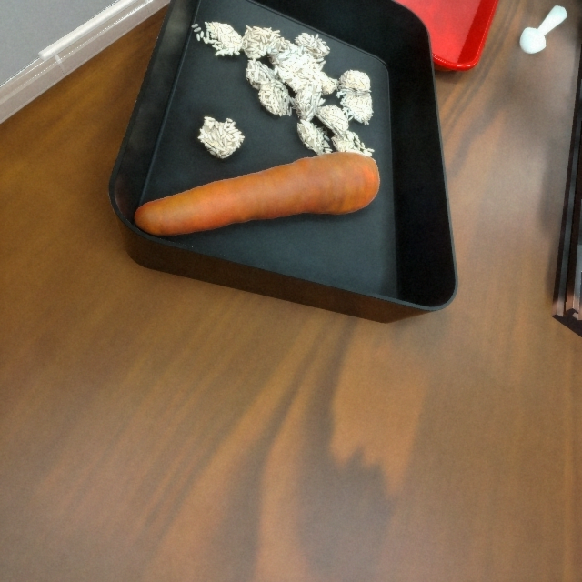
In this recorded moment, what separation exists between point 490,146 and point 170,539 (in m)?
0.40

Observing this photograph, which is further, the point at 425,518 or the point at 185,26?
the point at 185,26

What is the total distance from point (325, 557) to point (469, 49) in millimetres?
460

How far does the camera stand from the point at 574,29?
58.2 centimetres

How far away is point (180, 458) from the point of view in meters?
0.19

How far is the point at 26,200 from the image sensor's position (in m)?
0.21

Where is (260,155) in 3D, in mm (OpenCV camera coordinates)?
(-20, -89, 273)

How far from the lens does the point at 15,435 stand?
170mm

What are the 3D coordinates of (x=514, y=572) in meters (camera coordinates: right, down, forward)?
(0.123, 0.154, 0.228)

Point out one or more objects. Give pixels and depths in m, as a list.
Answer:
- white spoon (531, 39): 0.490 m
- orange carrot (349, 190): 0.247 m

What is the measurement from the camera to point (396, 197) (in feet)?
1.00

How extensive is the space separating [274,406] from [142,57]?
0.778 ft

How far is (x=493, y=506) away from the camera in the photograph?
9.42 inches

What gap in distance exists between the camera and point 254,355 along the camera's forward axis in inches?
8.70

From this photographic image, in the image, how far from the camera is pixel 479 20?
1.490 feet

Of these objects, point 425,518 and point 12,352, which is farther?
point 425,518

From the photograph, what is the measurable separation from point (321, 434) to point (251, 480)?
43 millimetres

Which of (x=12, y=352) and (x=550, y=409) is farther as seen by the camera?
(x=550, y=409)
